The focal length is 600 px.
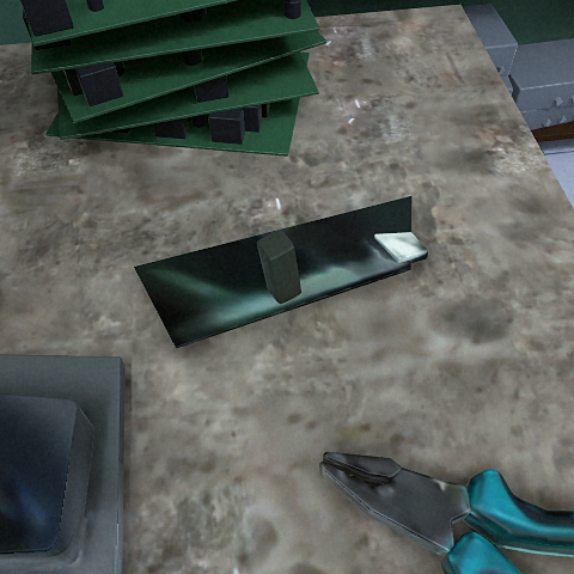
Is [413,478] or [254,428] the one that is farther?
[254,428]

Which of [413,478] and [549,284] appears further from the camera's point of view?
[549,284]

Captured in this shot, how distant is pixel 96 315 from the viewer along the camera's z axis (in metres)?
0.313

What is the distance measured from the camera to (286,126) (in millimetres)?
393

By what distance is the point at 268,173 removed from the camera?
0.371 metres

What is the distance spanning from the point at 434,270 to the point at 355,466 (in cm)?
12.5

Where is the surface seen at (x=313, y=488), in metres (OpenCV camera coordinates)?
(0.011, 0.086, 0.259)

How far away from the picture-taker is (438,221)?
345mm

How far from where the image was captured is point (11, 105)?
0.415 metres

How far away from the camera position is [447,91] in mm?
414

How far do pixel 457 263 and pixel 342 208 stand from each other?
73 millimetres

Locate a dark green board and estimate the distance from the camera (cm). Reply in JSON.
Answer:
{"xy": [188, 281], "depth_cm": 32.0}

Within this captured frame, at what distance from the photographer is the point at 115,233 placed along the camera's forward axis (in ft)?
1.132

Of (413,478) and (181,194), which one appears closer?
(413,478)

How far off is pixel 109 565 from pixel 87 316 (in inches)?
4.97

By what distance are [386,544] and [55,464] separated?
134 mm

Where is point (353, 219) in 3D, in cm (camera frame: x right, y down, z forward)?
(3.7, -3.8, 34.0)

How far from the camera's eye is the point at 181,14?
34.7cm
